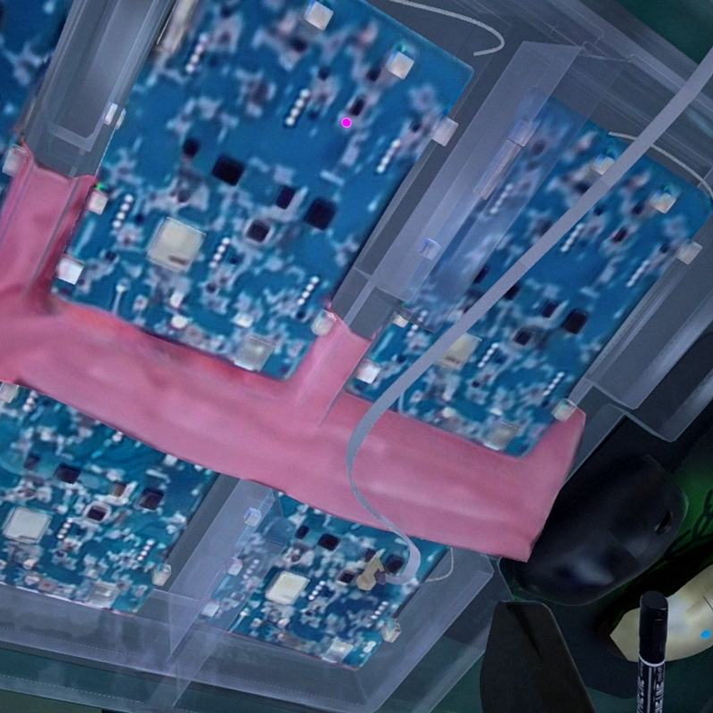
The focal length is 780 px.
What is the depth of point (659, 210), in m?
0.323
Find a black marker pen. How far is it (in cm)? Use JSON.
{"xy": [649, 676], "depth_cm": 32.6}
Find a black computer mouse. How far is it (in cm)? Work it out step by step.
Location: (608, 515)
Opposite edges: (537, 596), (672, 478)
Size in the image = √((672 - 537)² + (596 - 478)²) = 179 px
True size ≈ 10.6 cm
Distance = focal length · true size / size in the image = 780 · 10.6 / 179 = 46.2 cm
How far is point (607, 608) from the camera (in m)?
0.528
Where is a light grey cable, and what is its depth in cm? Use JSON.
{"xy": [689, 88], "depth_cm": 25.3}
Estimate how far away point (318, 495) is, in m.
0.348
